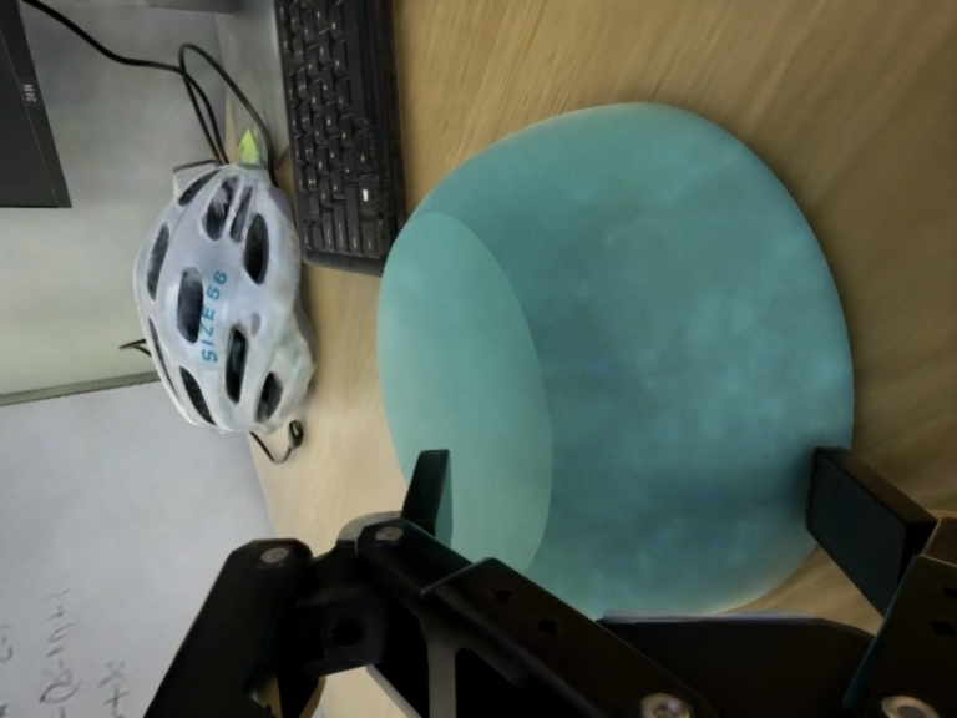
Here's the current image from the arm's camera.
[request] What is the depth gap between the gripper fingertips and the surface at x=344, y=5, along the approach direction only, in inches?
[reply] Looks like 8.6in.
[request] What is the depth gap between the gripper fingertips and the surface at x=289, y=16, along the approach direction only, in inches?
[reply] Looks like 11.3in.
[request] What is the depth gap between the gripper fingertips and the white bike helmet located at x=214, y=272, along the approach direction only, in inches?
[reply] Looks like 14.0in.
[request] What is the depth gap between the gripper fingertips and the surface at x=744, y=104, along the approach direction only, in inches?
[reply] Looks like 1.1in.
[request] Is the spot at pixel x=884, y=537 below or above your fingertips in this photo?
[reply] The spot at pixel x=884, y=537 appears below the fingertips in the photo.
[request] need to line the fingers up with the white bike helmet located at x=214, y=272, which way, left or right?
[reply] Left!
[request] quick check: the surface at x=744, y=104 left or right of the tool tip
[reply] Easy: right.
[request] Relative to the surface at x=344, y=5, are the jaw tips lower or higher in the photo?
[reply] In the photo, the jaw tips appear lower than the surface at x=344, y=5.
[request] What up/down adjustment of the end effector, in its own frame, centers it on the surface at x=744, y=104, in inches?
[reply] Go 3.5in up.
